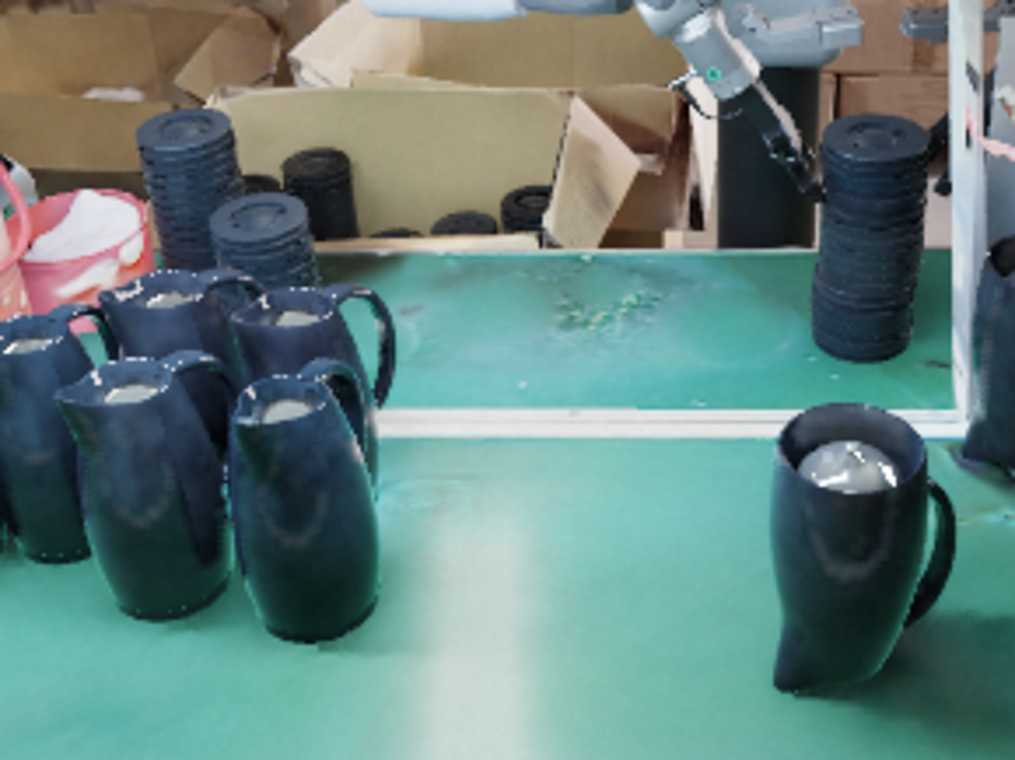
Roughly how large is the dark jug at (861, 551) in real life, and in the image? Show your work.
True span ≈ 22.3 cm
Endpoints: (856, 403), (867, 676)
Apparent span = √((867 − 856)² + (676 − 403)²) = 273 px
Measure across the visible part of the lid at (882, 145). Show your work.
True span ≈ 10.8 cm
Endpoints: (823, 145), (927, 145)
Apparent span = 927 − 823 = 104 px
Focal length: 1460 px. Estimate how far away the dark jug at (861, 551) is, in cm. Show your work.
Depth = focal length × true span / apparent span = 1460 × 22.3 / 273 = 119.3 cm
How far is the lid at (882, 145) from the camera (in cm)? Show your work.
Depth = focal length × true span / apparent span = 1460 × 10.8 / 104 = 151.6 cm
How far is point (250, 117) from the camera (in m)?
2.450
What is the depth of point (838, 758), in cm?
115.0
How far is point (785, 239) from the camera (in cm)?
186.2
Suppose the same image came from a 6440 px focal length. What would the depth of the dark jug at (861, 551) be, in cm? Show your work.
Depth = focal length × true span / apparent span = 6440 × 22.3 / 273 = 526.1 cm
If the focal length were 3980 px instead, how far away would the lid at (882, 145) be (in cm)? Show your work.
Depth = focal length × true span / apparent span = 3980 × 10.8 / 104 = 413.3 cm
